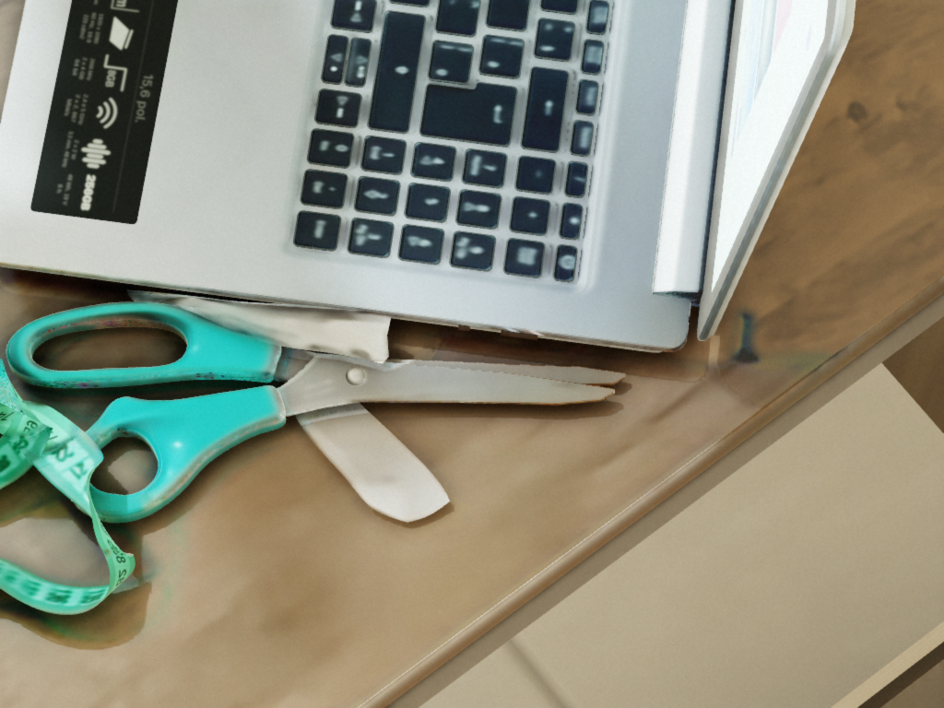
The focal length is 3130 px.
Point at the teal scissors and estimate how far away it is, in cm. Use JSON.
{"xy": [206, 435], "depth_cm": 107.7}
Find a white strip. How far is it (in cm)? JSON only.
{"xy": [365, 463], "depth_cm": 108.4}
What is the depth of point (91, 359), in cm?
109.7
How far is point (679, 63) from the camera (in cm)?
112.8
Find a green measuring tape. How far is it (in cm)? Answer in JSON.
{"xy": [70, 467], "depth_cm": 105.6}
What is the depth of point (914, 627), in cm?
185.1
